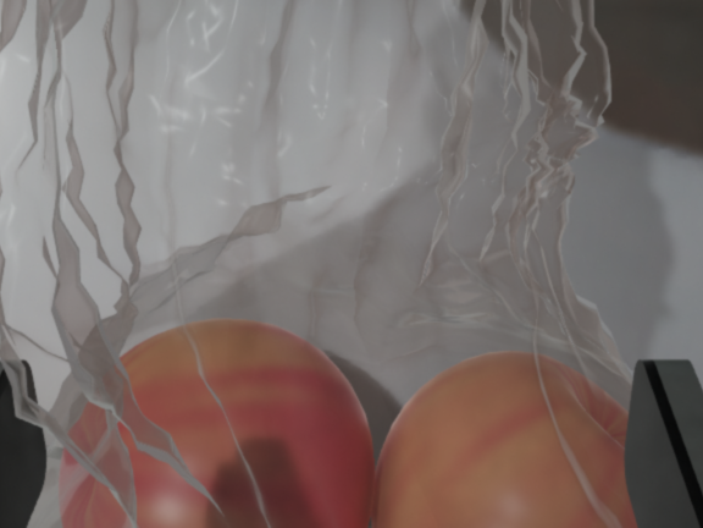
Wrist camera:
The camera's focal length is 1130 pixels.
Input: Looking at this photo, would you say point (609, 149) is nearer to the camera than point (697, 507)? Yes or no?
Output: no
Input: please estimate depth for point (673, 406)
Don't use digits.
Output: one hundred forty-three millimetres
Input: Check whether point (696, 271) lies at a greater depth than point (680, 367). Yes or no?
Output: yes
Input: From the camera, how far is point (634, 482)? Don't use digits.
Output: one hundred fifty-eight millimetres
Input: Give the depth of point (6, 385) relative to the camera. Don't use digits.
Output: one hundred fifty-one millimetres
